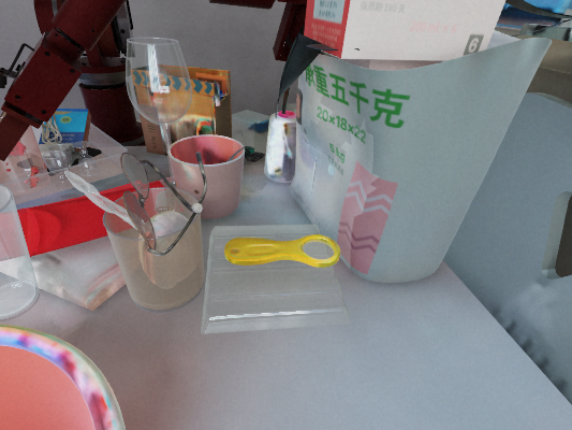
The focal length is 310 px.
Prompt: Compute the depth of the white container at (424, 128) in camera coordinates. In cm, please.
Response: 25.4

Prompt: How far from the camera would you say the dark framed eyeglasses at (137, 173) is in cm?
Response: 29.9

Prompt: Which object, the spot at pixel (47, 275) or the spot at pixel (367, 76), has more distance to the camera?
Response: spot at pixel (47, 275)

Prompt: Is the clear ribbed package at (244, 297) nearer to the point the photo was taken from than the clear wine glass at (159, 61)?
Response: Yes.

Prompt: how far is it the spot at pixel (47, 275) to the dark framed eyeglasses at (137, 173)
In cm, please.
Response: 13.4

Prompt: please estimate depth for the spot at pixel (342, 182)
In cm, please.
Response: 34.6

Prompt: Let me check the distance from the clear wine glass at (159, 61) to the white container at (424, 128). In cm, please.
Response: 29.5

